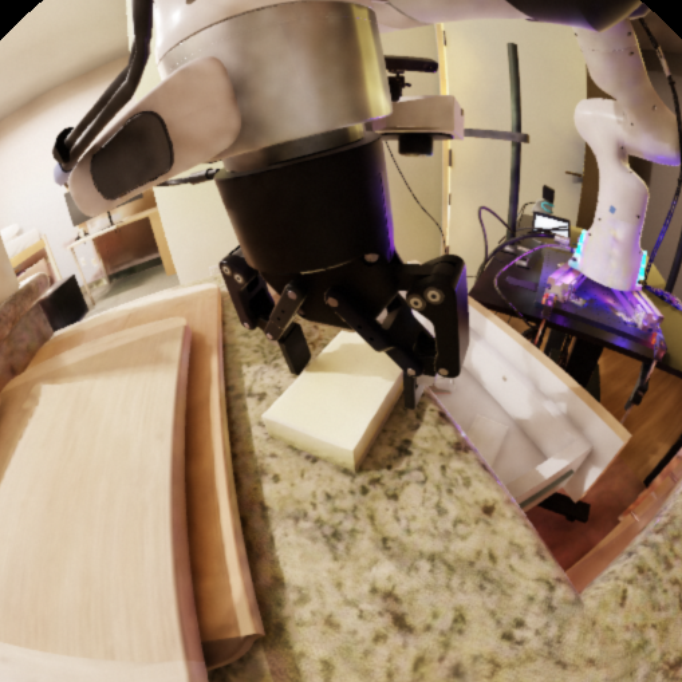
(1) How much distance separates the camera from the wooden cutting board at pixel (208, 528) (centimeters)?
Solution: 14.6
(2) What depth would a depth sensor at the camera report for the surface at (594, 606) (centimeters)?
Solution: 9.2
(3) Okay, the surface at (363, 546) versus the surface at (125, 405): which one's closer to the camera?
Solution: surface at (363, 546)
(4) Give the depth of the surface at (391, 259) relative to the camera. Answer in centimeters.
Solution: 15.2
